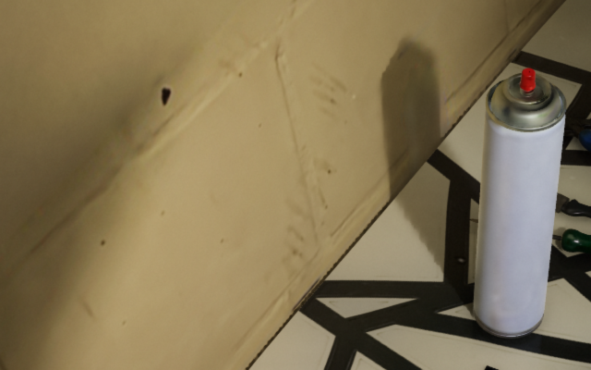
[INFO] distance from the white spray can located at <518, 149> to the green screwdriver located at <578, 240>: 0.205 m.
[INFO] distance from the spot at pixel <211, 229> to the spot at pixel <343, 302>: 0.159 m.
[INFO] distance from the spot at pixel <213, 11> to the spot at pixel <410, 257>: 0.289 m.
